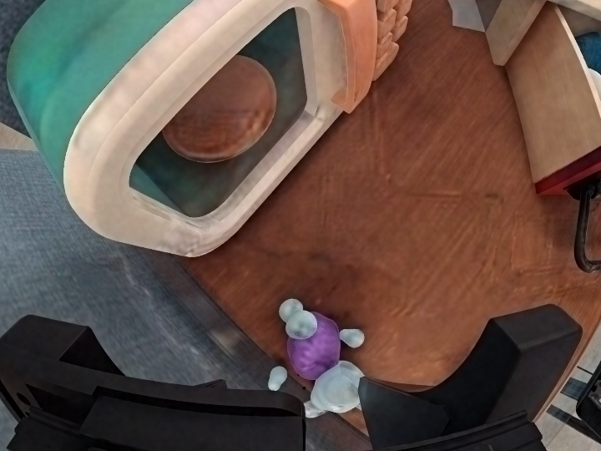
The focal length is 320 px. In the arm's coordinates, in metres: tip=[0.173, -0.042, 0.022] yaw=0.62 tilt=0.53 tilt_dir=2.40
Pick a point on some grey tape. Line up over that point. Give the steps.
Grey tape: pixel (464, 12)
Spot straight below the gripper: (299, 370)
Gap right in the picture ~ 0.165 m
Gap up in the picture ~ 0.276 m
Picture right, in the arm's axes = (cos(yaw), sin(yaw)) = (cos(0.62), sin(0.62)) = (0.814, 0.581)
Picture up, in the arm's axes = (-sin(yaw), cos(yaw)) = (-0.581, 0.814)
Move = gap right * picture right + gap up * picture up = 0.165 * (0.814, 0.581) + 0.276 * (-0.581, 0.814) = (-0.026, 0.321) m
New position = tip + move = (0.173, -0.042) + (-0.026, 0.321) = (0.147, 0.279) m
Length of the move = sqrt((-0.026)**2 + 0.321**2) = 0.322 m
Lined up to begin with (within 0.02 m)? 0.322 >= 0.02, so no
